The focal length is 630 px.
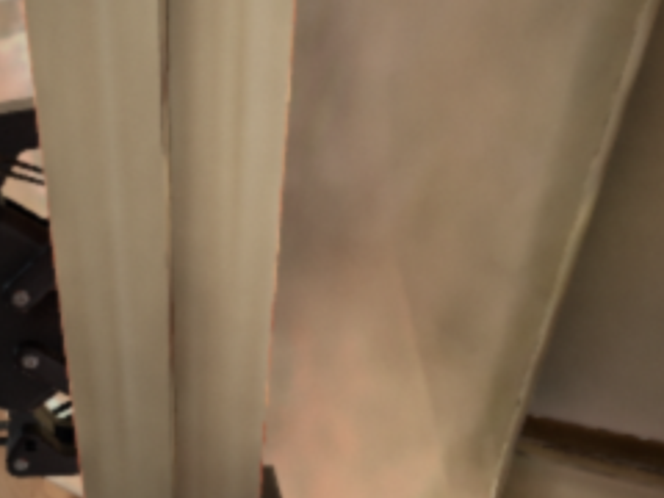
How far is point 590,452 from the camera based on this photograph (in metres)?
0.236

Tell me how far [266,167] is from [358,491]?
19.0cm

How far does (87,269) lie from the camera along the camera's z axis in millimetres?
89

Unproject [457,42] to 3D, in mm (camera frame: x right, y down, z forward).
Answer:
(28, -51, 194)

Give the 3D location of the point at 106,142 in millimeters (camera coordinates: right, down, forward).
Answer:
(-32, -14, 84)

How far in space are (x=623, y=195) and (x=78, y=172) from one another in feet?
0.513

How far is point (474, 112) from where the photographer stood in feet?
0.641

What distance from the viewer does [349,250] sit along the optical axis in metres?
0.226

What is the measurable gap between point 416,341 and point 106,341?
5.57 inches

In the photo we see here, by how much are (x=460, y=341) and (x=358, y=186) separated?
6.0 centimetres

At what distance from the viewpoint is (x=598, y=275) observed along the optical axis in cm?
20.4

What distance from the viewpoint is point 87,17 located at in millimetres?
79

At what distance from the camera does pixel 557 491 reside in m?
0.224

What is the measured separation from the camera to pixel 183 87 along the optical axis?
0.090 m
